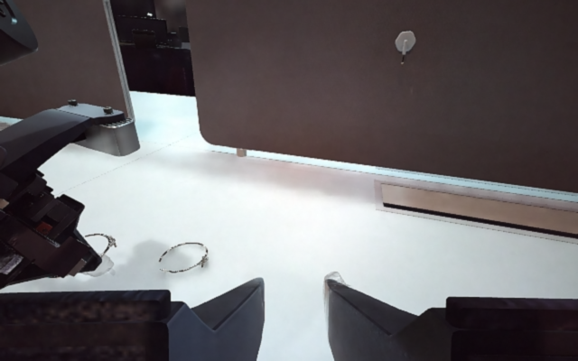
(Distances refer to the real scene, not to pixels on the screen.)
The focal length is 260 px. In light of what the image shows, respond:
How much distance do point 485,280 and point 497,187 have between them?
0.313 m

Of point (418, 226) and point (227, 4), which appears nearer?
point (418, 226)

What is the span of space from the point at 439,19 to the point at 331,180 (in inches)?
12.42

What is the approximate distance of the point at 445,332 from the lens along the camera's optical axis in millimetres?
34

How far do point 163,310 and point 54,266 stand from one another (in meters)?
0.131

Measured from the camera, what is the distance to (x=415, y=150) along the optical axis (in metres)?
0.503

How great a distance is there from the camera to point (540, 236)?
0.375m

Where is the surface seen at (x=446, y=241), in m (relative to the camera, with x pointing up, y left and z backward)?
(-0.083, -0.216, -0.355)

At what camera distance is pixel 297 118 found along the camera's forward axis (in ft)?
1.762

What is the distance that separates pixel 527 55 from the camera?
15.81 inches

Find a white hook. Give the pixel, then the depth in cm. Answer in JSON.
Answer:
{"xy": [404, 45], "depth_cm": 43.2}

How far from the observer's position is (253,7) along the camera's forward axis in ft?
1.550

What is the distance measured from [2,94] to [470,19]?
1.131m

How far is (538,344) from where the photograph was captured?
33mm

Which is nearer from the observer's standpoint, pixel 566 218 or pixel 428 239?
pixel 428 239

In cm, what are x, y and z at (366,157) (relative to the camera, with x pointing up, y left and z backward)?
(4.7, -15.9, -53.4)

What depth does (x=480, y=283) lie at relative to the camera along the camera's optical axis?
289 mm

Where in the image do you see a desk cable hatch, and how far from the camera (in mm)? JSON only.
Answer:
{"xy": [524, 218], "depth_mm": 416}
